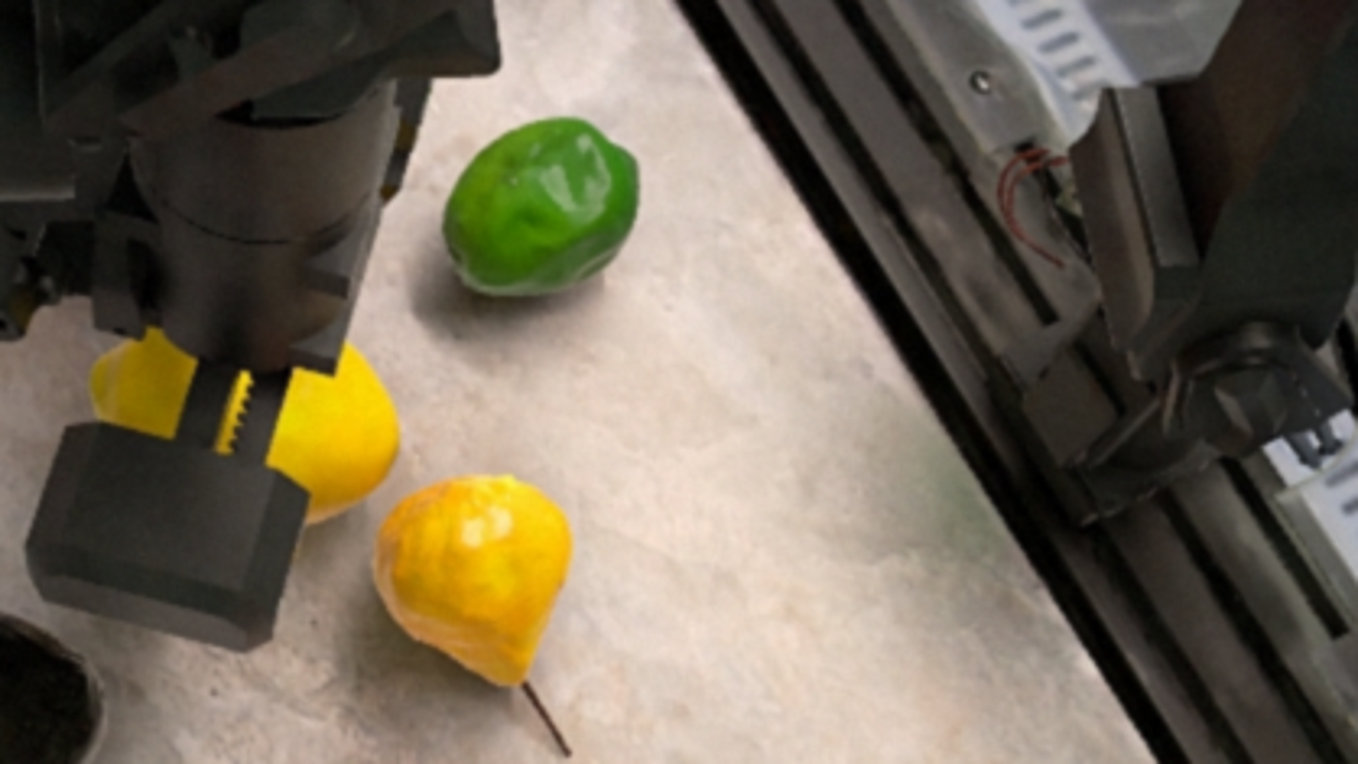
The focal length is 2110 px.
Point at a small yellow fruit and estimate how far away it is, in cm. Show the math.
Location: (508, 573)
Endpoints: (393, 616), (551, 616)
Apparent span = 551 − 393 = 158 px
True span ≈ 4.6 cm
Depth = focal length × true span ÷ apparent span = 2110 × 4.6 ÷ 158 = 61.4 cm
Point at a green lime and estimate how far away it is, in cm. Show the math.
Location: (563, 199)
Endpoints: (445, 206), (640, 206)
Apparent span = 640 − 445 = 195 px
True span ≈ 6.1 cm
Depth = focal length × true span ÷ apparent span = 2110 × 6.1 ÷ 195 = 66.0 cm
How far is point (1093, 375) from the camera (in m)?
0.645
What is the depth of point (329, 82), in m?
0.425
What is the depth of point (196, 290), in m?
0.495
